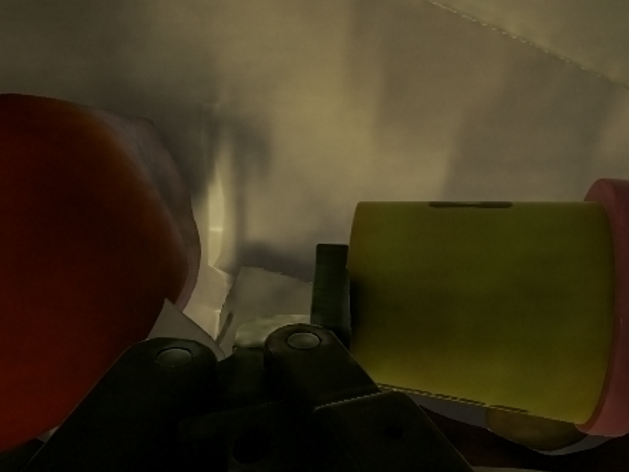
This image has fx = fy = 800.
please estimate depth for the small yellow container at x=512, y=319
~143 mm.

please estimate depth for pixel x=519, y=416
~215 mm.

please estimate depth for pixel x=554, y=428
~207 mm.

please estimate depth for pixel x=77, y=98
~196 mm.

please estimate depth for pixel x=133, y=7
~184 mm.

